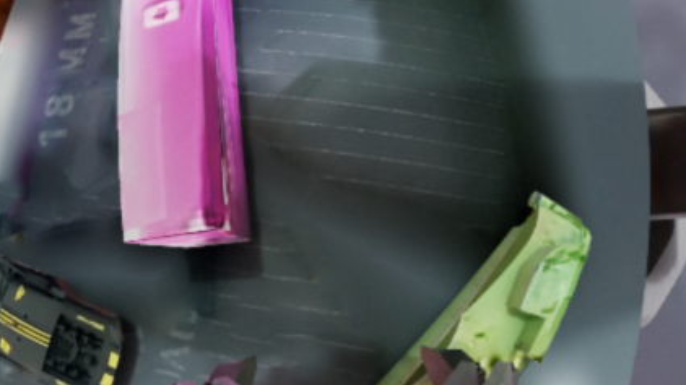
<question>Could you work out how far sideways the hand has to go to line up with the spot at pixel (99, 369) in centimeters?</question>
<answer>Roughly 17.4 cm left for the spot at pixel (99, 369).</answer>
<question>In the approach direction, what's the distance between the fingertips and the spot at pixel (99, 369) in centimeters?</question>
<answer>The spot at pixel (99, 369): 5.8 cm.</answer>
